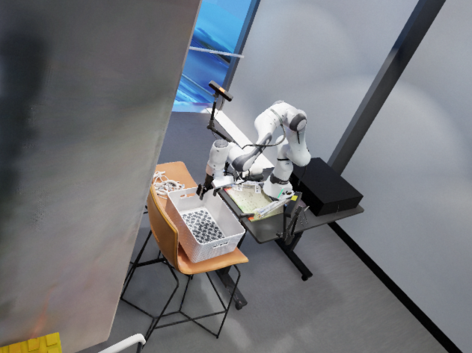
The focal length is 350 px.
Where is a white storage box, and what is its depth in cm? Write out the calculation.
Position in the image: (191, 204)
Edges: (189, 188), (221, 255)
Span in the image = sqrt((221 - 189)^2 + (255 - 188)^2) = 74 px
Physical span: about 40.7 cm
Distance from the camera = focal length * physical span / span in the image = 350 * 40.7 / 74 = 192.5 cm
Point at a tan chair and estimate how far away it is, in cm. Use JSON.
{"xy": [170, 240], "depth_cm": 160.9}
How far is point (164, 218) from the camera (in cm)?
160.5
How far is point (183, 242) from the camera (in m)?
1.815
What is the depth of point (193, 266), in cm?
175.6
